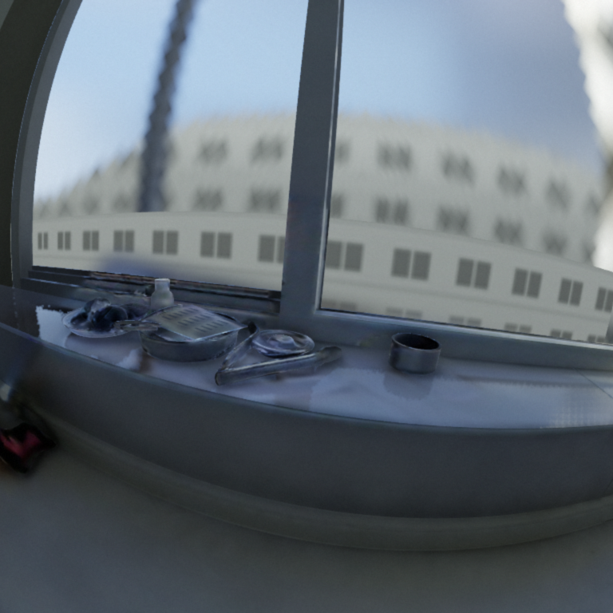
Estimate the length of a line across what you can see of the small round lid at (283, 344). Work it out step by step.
Actual span ≈ 7.7 cm
Endpoints: (250, 344), (314, 344)
Span in the image = 314 − 250 = 64 px
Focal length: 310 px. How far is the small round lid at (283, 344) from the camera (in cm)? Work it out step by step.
Depth = focal length × actual span / span in the image = 310 × 7.7 / 64 = 37.3 cm
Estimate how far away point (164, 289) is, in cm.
41.7
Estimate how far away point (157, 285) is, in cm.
41.3
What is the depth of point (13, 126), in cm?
46.0
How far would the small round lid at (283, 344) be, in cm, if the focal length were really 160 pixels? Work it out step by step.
Depth = focal length × actual span / span in the image = 160 × 7.7 / 64 = 19.2 cm
